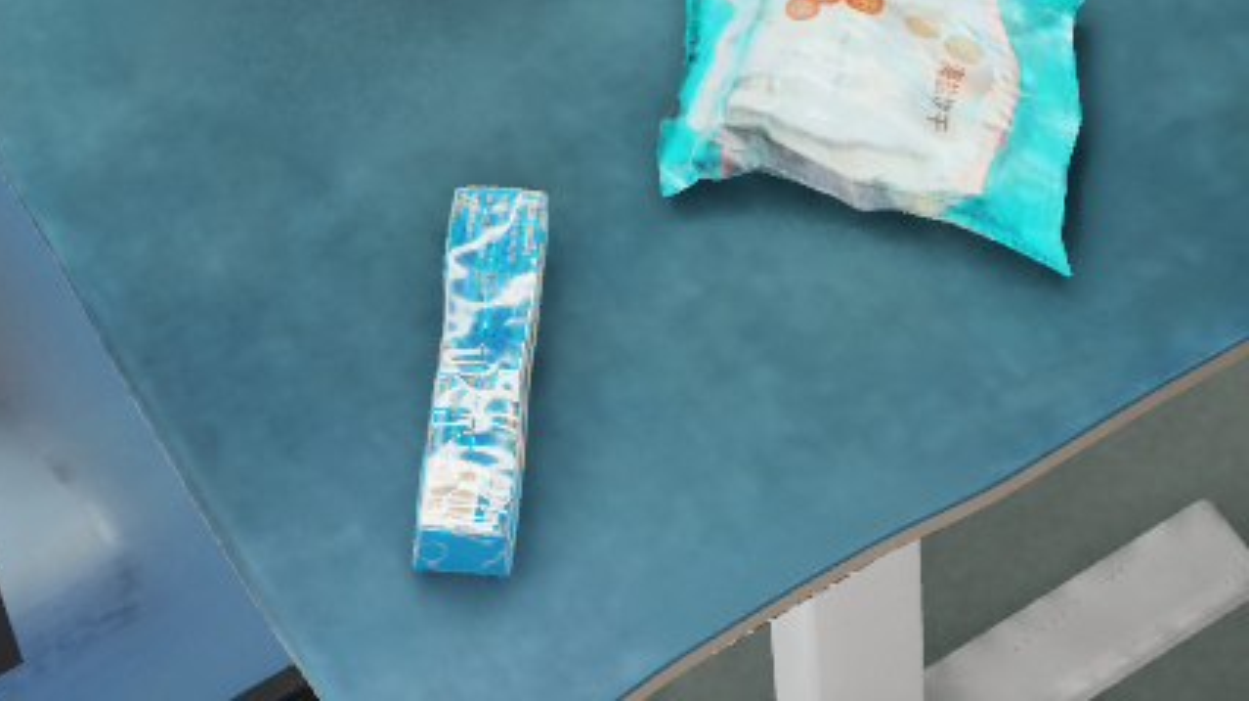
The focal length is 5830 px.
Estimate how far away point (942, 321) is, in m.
3.080
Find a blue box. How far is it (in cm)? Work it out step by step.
Position in the image: (496, 218)
Edge pixels: (461, 571), (501, 187)
Apparent size = sqrt((501 - 461)**2 + (571 - 187)**2) = 386 px
Actual size ~ 20.9 cm
Depth = focal length * actual size / apparent size = 5830 * 20.9 / 386 = 315.7 cm
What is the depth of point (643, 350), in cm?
308.4
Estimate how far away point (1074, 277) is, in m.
3.089
